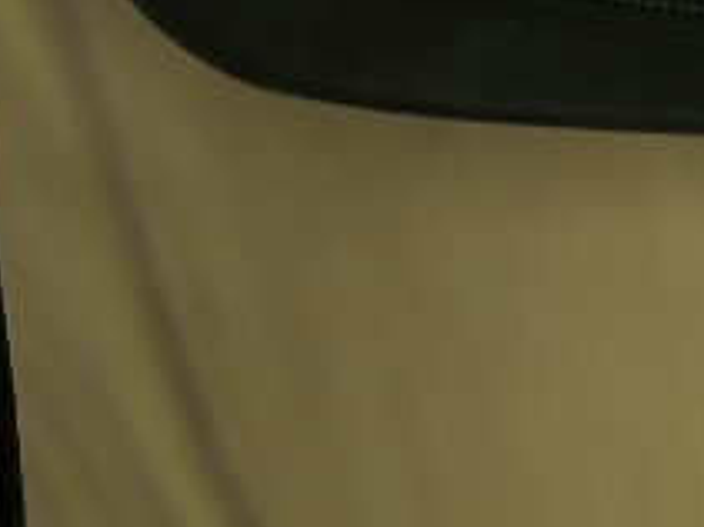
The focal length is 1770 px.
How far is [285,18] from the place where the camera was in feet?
0.461

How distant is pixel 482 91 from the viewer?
148mm

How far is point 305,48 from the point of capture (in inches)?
5.60

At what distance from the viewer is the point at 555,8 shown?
0.145 metres

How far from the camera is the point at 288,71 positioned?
143mm

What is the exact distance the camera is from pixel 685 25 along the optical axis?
0.149 meters

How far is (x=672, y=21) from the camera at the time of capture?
0.489 feet

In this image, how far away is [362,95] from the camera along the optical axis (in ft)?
0.478

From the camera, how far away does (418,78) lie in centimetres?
14.6
